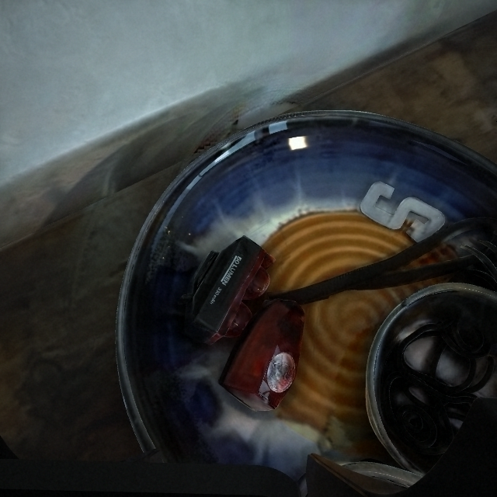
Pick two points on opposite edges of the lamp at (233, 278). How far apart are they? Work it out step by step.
Physical size ≈ 6.6 cm
Opposite edges: (196, 340), (255, 242)
Size in the image = sqrt((255 - 196)^2 + (340 - 242)^2) = 114 px
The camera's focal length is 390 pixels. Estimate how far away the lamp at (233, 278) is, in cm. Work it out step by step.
Distance from the camera = focal length * physical size / size in the image = 390 * 6.6 / 114 = 22.6 cm
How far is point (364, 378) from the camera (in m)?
0.232
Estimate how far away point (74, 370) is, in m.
0.239
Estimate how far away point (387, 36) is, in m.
0.373
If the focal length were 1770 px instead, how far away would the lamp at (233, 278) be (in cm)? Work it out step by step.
Distance from the camera = focal length * physical size / size in the image = 1770 * 6.6 / 114 = 102.5 cm
